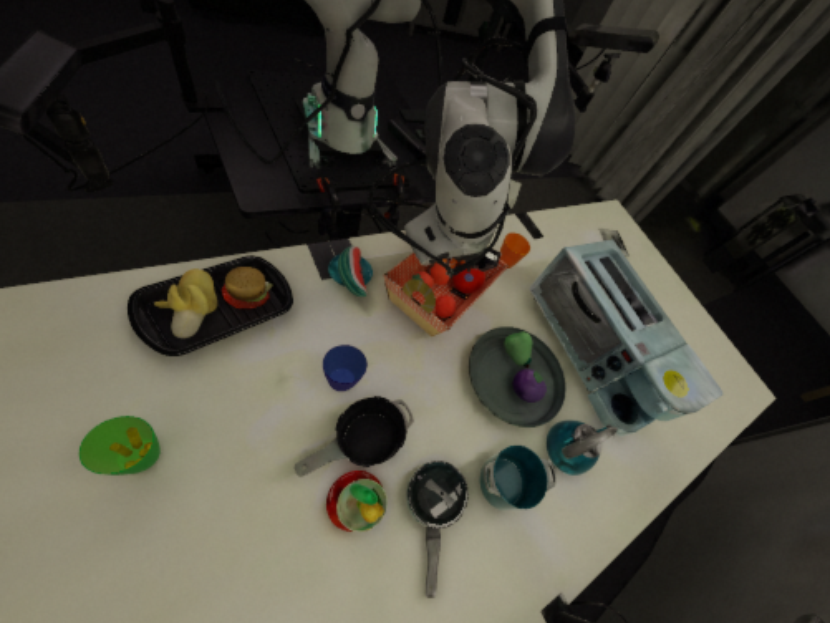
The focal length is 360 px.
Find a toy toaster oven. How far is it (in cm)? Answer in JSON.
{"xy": [597, 323], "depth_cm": 82.8}
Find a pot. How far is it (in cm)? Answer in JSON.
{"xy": [360, 429], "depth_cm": 68.2}
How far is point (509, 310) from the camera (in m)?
0.97
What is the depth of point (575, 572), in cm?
70.6
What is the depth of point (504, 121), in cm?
41.2
